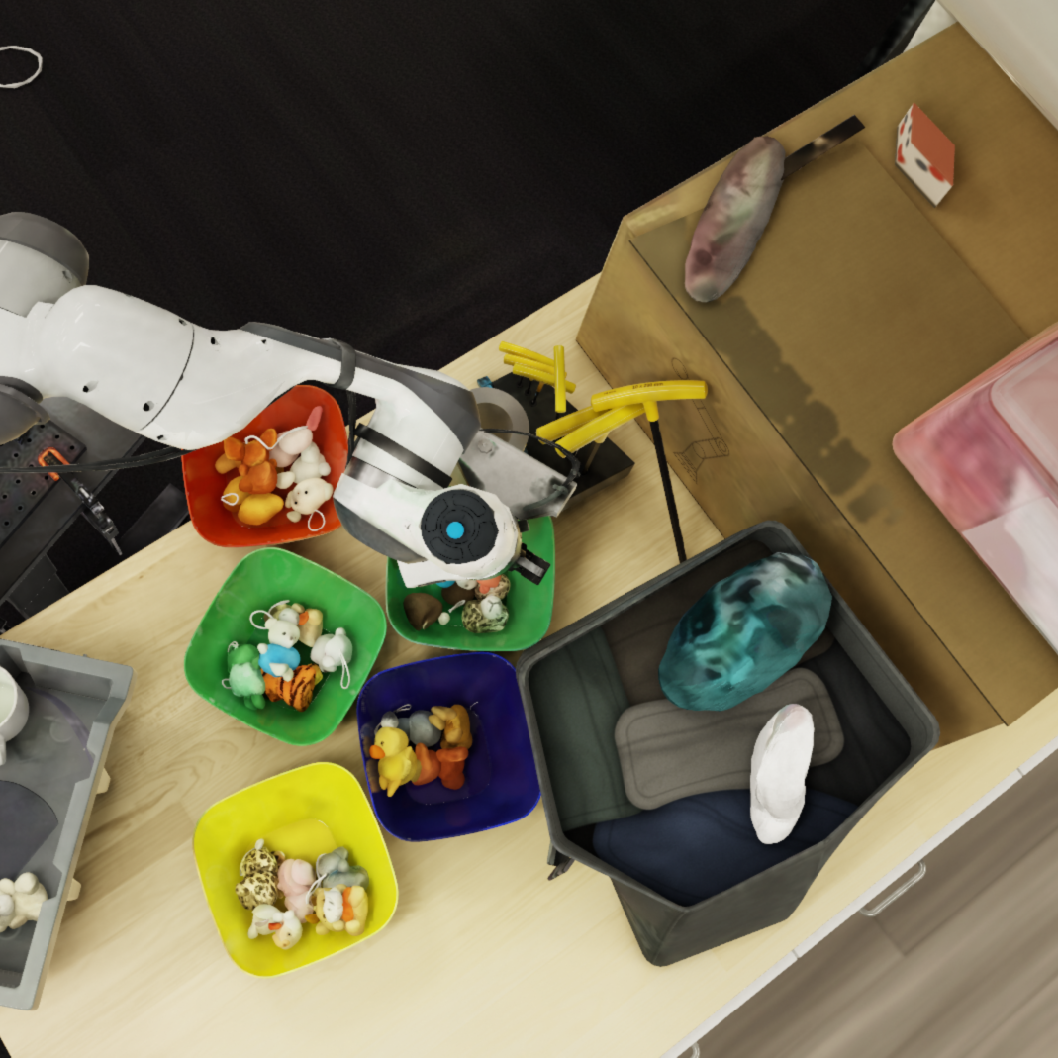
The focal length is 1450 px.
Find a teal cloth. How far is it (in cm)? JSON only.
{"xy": [784, 605], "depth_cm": 142.9}
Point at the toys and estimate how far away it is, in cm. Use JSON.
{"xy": [306, 464], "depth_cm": 177.3}
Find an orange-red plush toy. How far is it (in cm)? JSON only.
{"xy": [450, 774], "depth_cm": 166.4}
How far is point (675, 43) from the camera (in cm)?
316.5
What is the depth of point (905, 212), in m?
1.635
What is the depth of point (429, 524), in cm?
133.5
